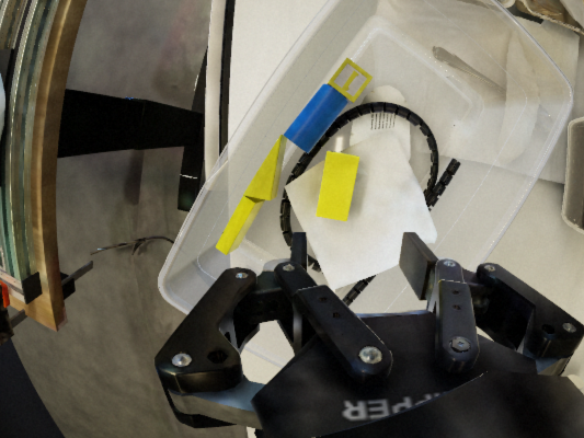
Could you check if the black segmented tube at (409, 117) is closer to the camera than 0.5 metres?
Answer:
yes
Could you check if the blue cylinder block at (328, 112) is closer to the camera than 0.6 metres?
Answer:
yes
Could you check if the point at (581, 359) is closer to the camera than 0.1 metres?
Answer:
no
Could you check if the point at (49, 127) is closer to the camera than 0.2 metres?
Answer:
no
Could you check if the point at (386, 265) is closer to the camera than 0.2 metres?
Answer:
no
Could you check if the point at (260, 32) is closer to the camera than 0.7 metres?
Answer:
yes
